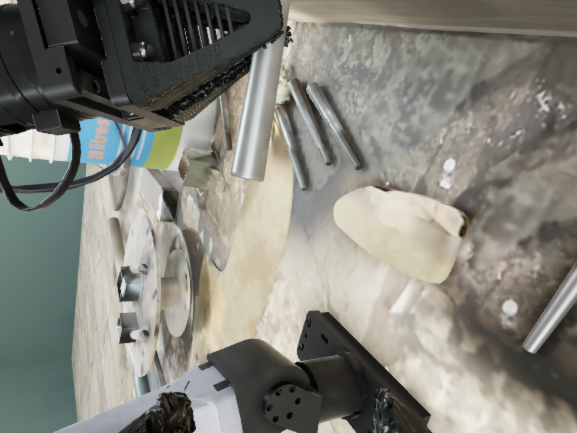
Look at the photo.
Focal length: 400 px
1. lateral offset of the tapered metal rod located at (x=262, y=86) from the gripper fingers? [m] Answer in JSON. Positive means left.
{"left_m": 0.014}
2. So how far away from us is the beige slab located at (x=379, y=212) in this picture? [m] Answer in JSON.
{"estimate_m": 0.400}
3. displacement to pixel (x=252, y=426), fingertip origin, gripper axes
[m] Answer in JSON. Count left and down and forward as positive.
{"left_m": 0.042, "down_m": 0.186, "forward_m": 0.172}
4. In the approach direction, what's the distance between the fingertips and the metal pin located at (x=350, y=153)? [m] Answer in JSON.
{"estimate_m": 0.389}
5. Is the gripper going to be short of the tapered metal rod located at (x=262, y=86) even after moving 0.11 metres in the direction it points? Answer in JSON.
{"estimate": true}
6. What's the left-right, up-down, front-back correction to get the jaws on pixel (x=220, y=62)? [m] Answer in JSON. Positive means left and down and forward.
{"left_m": 0.033, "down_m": -0.081, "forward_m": 0.145}
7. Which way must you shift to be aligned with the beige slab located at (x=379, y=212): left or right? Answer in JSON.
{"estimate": "right"}
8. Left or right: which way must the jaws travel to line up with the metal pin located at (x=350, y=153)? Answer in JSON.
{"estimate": "right"}
